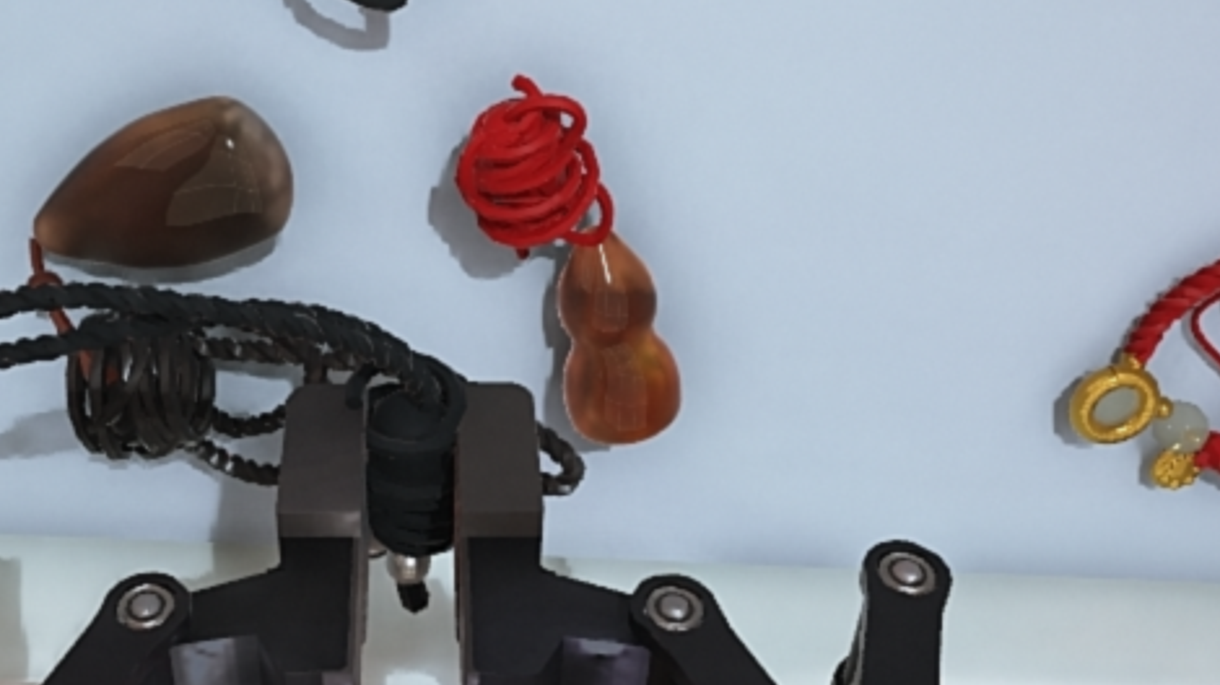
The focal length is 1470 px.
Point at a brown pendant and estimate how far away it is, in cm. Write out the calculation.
Location: (216, 146)
Endpoints: (44, 202), (293, 168)
Span in the image = √((293 - 44)² + (202 - 168)²) = 251 px
True span ≈ 3.5 cm
Depth = focal length × true span / span in the image = 1470 × 3.5 / 251 = 20.5 cm
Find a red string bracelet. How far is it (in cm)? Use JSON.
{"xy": [1107, 390], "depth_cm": 22.9}
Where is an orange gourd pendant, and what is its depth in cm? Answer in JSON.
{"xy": [603, 359], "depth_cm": 21.1}
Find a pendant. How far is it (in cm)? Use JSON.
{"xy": [419, 489], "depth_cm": 14.1}
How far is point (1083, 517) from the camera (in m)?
0.249
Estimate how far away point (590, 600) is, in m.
0.128
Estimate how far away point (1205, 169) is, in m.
0.218
